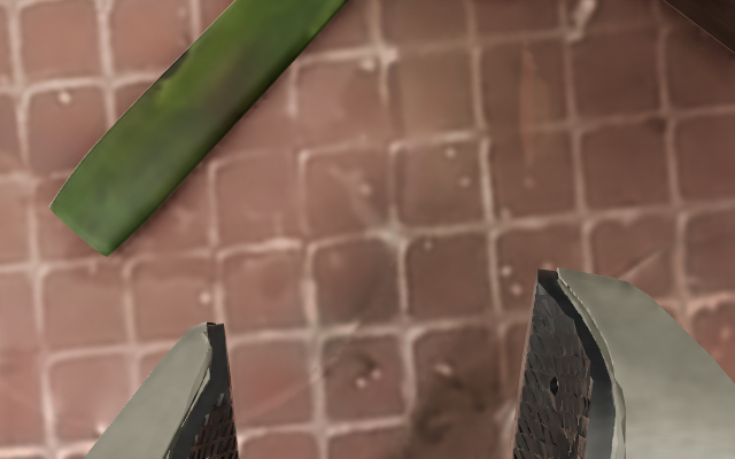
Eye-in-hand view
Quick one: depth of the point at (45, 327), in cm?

22.1 cm

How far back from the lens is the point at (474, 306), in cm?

21.6 cm

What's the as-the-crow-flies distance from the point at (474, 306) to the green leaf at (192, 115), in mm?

85 mm

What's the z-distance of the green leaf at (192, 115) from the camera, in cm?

21.4 cm

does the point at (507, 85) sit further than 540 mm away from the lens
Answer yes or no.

no

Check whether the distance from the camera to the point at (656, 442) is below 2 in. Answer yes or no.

no

